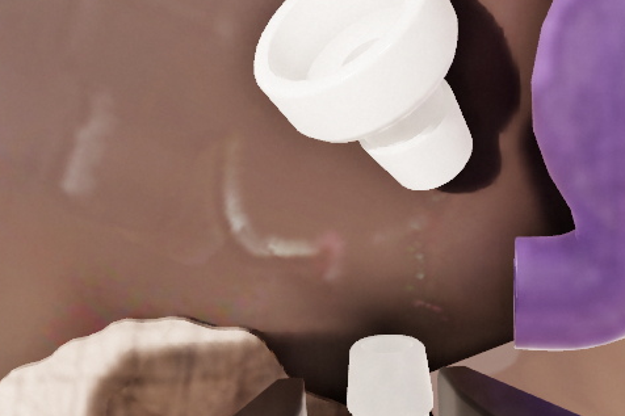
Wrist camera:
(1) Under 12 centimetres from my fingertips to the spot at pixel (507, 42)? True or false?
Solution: True
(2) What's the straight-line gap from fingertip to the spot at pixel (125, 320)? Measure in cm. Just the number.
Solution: 4.1
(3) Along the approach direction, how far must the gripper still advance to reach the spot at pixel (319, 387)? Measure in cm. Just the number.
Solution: 1.7
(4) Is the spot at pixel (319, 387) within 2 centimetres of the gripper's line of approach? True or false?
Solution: True
